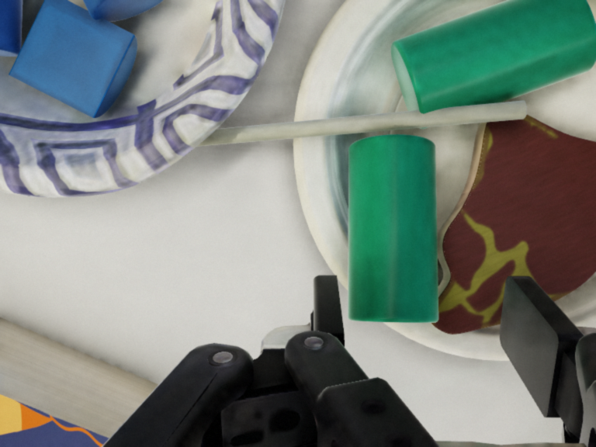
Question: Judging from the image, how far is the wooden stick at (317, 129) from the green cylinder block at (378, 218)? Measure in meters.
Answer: Roughly 0.036 m in a straight line.

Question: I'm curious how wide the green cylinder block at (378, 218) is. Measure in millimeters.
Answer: About 29 mm, judging by the image.

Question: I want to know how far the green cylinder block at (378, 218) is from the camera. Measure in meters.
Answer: About 0.186 m from the camera.

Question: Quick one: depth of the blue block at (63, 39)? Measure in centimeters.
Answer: 19.7 cm or so.

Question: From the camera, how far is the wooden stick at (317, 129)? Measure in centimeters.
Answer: It's roughly 19.5 cm from the lens.

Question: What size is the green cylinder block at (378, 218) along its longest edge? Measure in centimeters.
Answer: Approximately 5.9 cm.

